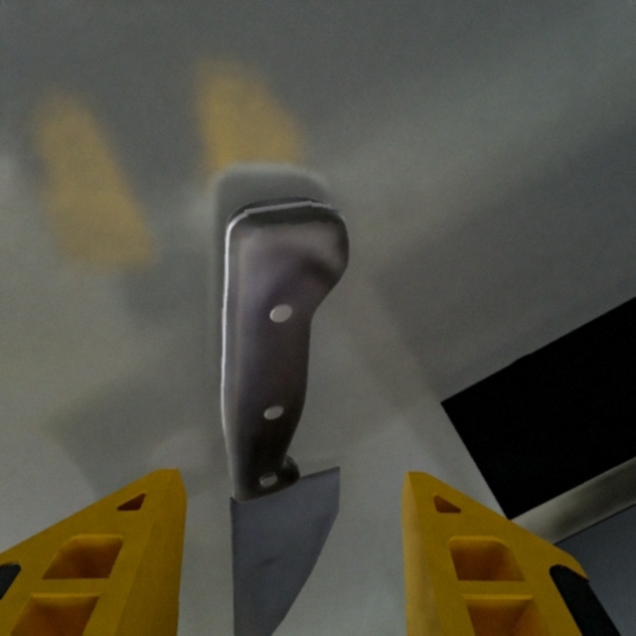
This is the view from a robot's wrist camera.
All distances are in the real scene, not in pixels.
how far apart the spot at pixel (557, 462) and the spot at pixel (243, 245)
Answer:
Measured in 3D, the distance from the spot at pixel (557, 462) to the spot at pixel (243, 245) is 4.5 inches.
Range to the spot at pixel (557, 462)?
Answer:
The spot at pixel (557, 462) appears at a camera distance of 6.6 inches.
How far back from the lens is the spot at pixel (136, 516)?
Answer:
The camera sees the spot at pixel (136, 516) at a depth of 4.1 inches.
